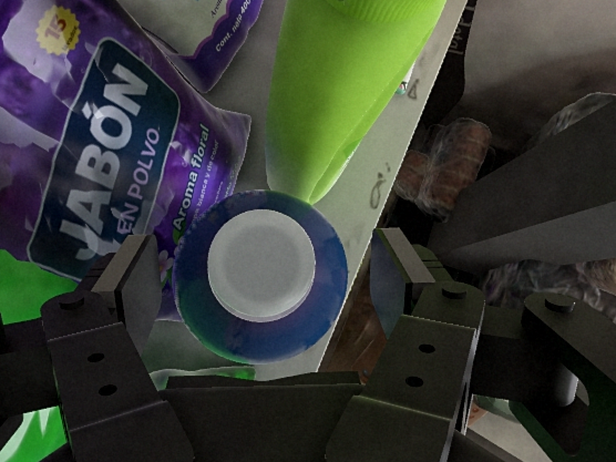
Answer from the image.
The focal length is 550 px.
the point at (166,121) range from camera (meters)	0.32
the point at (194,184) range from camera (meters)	0.35
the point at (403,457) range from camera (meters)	0.06
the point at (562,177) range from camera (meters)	0.76
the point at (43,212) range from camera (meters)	0.28
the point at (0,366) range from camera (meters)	0.10
